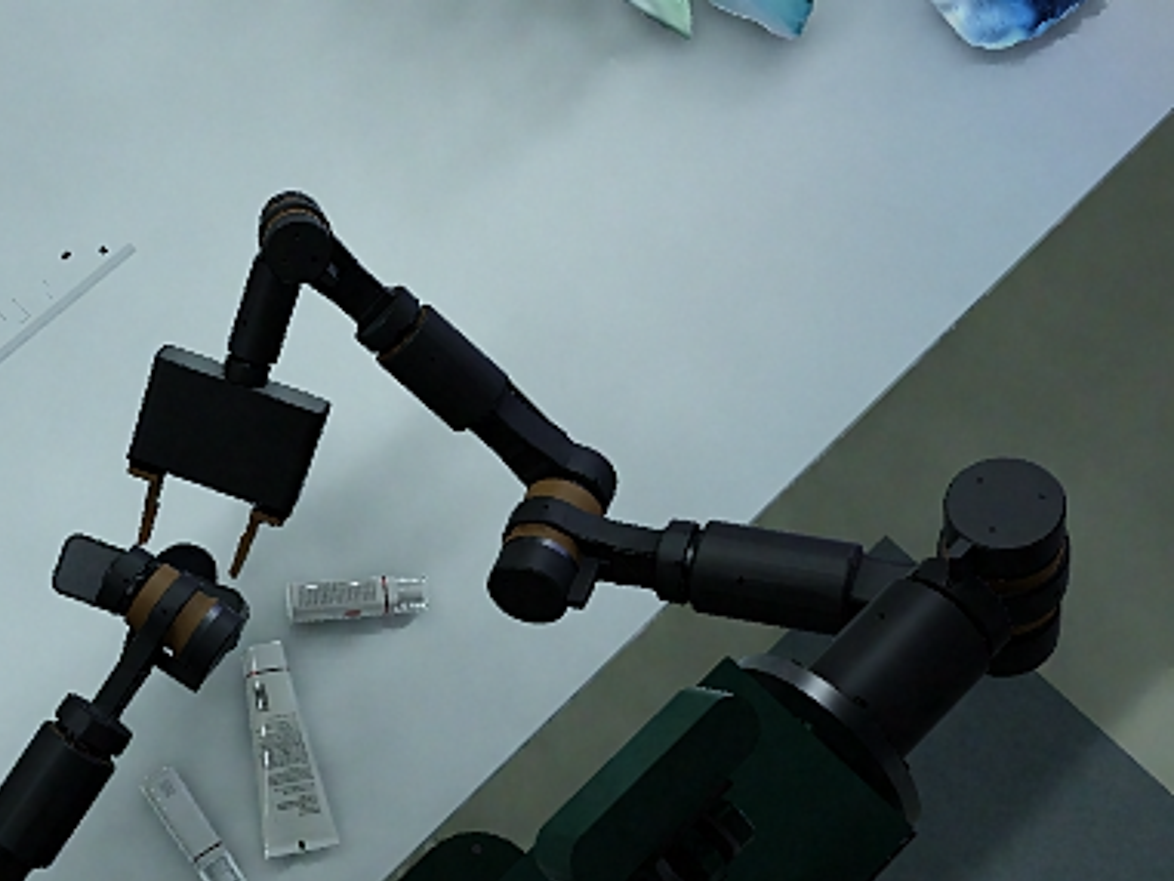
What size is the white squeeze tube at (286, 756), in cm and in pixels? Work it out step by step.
Actual span ≈ 15.5 cm
Edges: (272, 668), (302, 849)
Span in the image = √((302 - 272)² + (849 - 668)²) = 183 px
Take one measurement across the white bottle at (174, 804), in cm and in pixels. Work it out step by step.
Actual span ≈ 8.9 cm
Edges: (153, 773), (212, 861)
Span in the image = √((212 - 153)² + (861 - 773)²) = 106 px
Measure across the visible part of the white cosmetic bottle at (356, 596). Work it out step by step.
Actual span ≈ 9.5 cm
Edges: (287, 602), (396, 594)
Span in the image = √((396 - 287)² + (602 - 594)²) = 109 px
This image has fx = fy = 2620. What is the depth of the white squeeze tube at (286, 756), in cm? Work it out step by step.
Depth = focal length · actual span / span in the image = 2620 · 15.5 / 183 = 221.9 cm
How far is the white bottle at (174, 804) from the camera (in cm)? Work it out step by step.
Depth = focal length · actual span / span in the image = 2620 · 8.9 / 106 = 220.0 cm
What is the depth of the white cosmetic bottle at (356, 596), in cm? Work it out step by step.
Depth = focal length · actual span / span in the image = 2620 · 9.5 / 109 = 228.3 cm
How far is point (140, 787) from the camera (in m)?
2.196
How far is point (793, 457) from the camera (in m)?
2.358
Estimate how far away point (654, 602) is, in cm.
229.6
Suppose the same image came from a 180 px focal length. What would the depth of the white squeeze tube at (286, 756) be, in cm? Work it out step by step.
Depth = focal length · actual span / span in the image = 180 · 15.5 / 183 = 15.2 cm
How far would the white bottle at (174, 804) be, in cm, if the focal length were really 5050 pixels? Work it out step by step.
Depth = focal length · actual span / span in the image = 5050 · 8.9 / 106 = 424.0 cm
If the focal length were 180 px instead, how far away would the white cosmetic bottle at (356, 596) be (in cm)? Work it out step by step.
Depth = focal length · actual span / span in the image = 180 · 9.5 / 109 = 15.7 cm
